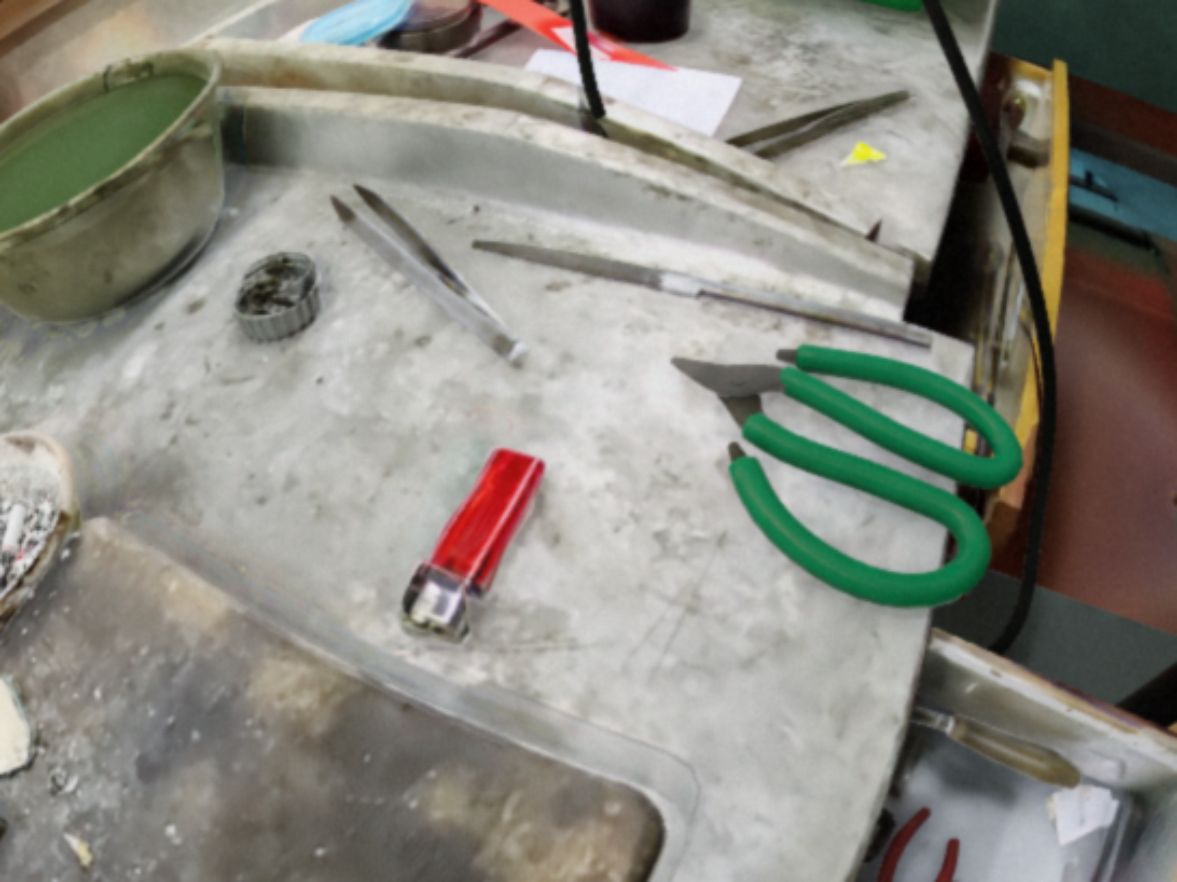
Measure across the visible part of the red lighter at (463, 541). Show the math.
True size ~ 2.3 cm
Endpoints: (439, 530), (502, 559)
Apparent size = sqrt((502 - 439)**2 + (559 - 530)**2) = 69 px
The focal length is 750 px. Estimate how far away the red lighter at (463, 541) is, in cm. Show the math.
Depth = focal length * true size / apparent size = 750 * 2.3 / 69 = 25.0 cm
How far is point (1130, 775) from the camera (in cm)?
34.2
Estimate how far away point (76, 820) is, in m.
0.170
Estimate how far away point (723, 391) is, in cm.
27.1
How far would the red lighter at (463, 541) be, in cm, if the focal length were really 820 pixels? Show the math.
Depth = focal length * true size / apparent size = 820 * 2.3 / 69 = 27.3 cm
